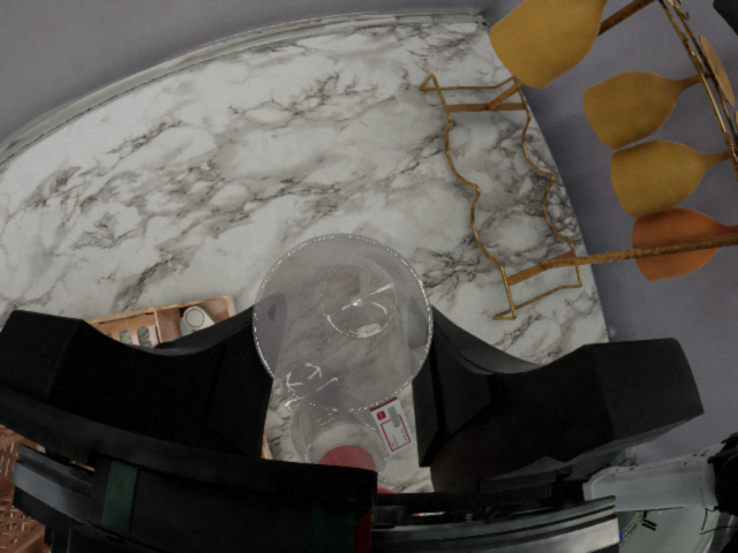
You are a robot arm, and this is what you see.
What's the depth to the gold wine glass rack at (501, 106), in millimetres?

433mm

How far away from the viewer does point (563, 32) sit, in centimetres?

21.4cm

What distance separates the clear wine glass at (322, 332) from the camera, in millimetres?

180mm

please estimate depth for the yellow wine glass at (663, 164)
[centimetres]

25.7cm

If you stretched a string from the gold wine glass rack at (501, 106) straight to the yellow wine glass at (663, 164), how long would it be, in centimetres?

24.5cm

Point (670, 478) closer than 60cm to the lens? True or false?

True

